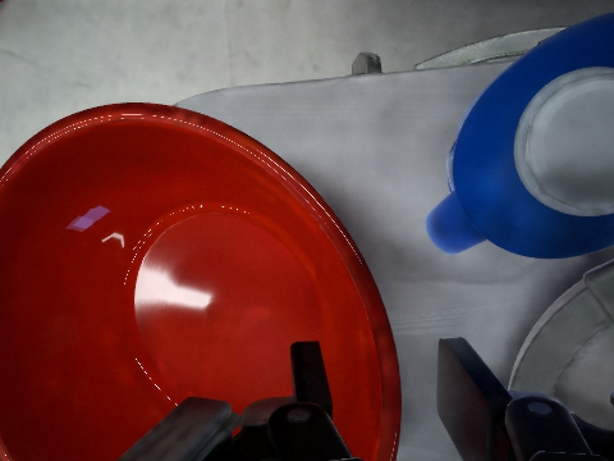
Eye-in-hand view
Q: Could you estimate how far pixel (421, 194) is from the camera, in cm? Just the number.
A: 23.0
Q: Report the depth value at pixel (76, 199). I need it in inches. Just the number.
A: 8.7
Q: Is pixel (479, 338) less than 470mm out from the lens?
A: Yes
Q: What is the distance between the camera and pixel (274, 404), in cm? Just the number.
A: 13.6
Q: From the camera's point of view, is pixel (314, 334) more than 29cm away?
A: No
